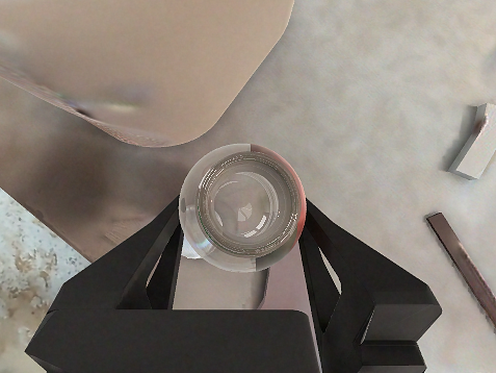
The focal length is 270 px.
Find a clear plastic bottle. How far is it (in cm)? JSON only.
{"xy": [227, 203], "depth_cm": 25.1}
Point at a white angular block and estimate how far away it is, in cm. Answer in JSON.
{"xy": [479, 140], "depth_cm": 30.3}
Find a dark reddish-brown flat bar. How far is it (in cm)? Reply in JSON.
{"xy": [454, 254], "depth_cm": 29.1}
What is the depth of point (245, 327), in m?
0.068
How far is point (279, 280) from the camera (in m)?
0.280
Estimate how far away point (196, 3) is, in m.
0.134
